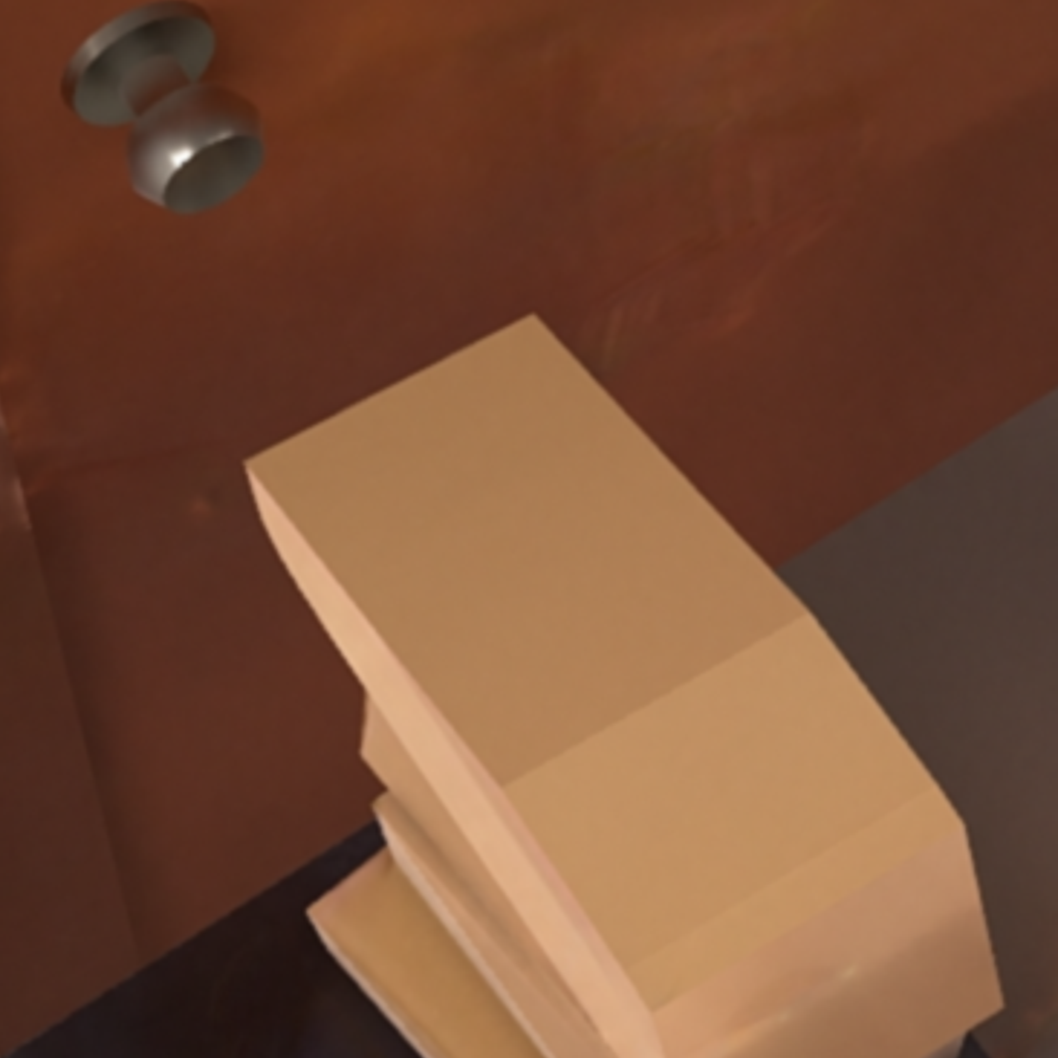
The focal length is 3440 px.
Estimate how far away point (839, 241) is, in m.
1.715
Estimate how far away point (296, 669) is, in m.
1.746
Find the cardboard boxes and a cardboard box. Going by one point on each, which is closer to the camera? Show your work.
Cardboard boxes: pixel (729, 955), depth ≈ 99.3 cm
Cardboard box: pixel (544, 1004), depth ≈ 116.5 cm
Depths: 99.3 < 116.5
Answer: cardboard boxes
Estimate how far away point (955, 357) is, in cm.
193.8
